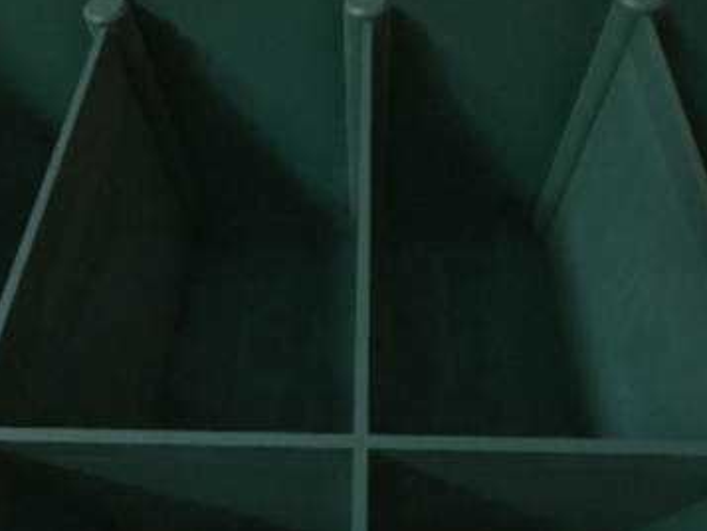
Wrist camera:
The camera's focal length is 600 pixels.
<question>I'm trying to figure out how much farther back the spot at pixel (349,300) is than the spot at pixel (620,367). Any idea? Reply in plain English.</question>
<answer>The gap is 2 in.</answer>
<question>Which sits in front relative to the camera, the spot at pixel (163,504) or the spot at pixel (456,238)? Reply in plain English.</question>
<answer>That's the spot at pixel (163,504).</answer>
<question>If you measured straight from the spot at pixel (68,100) to the spot at pixel (349,300) with a ruler, what would you get? Reply in plain English.</question>
<answer>About 4 in, straight-line.</answer>
